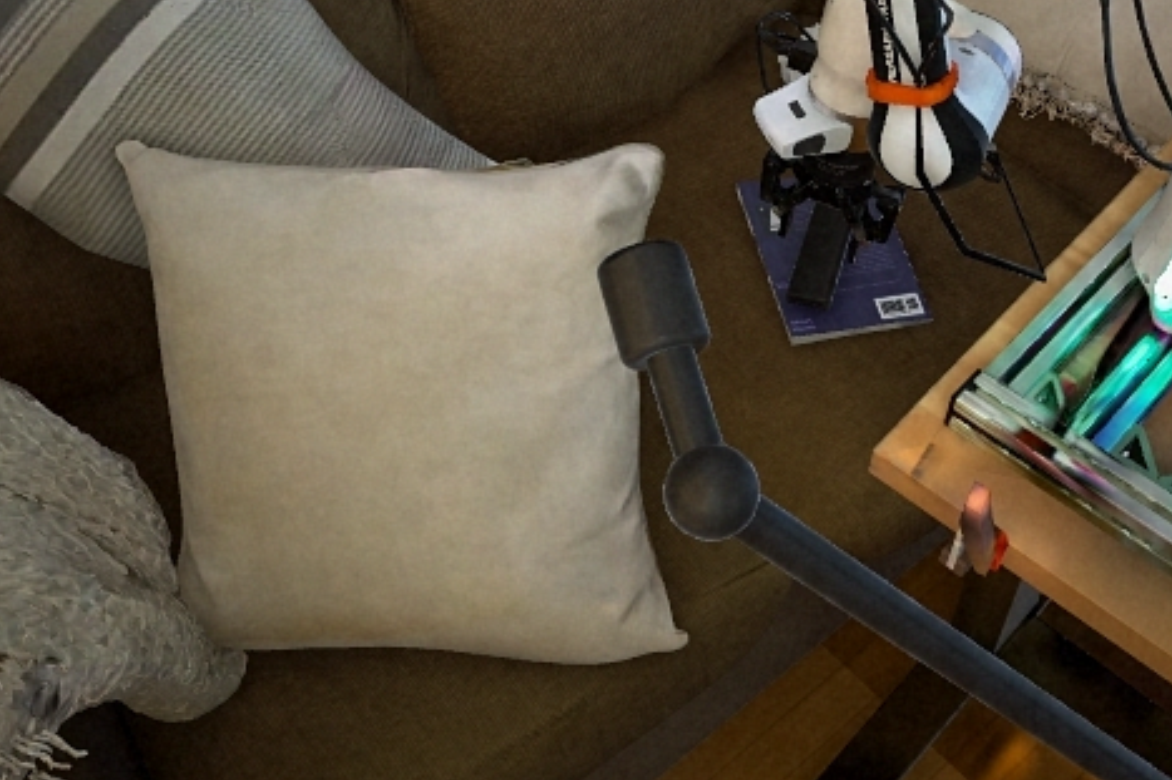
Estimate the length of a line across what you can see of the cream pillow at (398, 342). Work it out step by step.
True size ≈ 39.9 cm
Endpoints: (390, 165), (413, 646)
Apparent size = √((413 - 390)² + (646 - 165)²) = 482 px
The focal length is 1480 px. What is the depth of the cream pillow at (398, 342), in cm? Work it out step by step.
Distance from the camera = focal length · true size / apparent size = 1480 · 39.9 / 482 = 122.5 cm
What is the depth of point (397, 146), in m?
1.376
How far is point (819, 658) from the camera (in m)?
1.812
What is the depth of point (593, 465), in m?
1.228
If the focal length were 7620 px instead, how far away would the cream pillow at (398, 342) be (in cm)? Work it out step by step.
Distance from the camera = focal length · true size / apparent size = 7620 · 39.9 / 482 = 630.8 cm
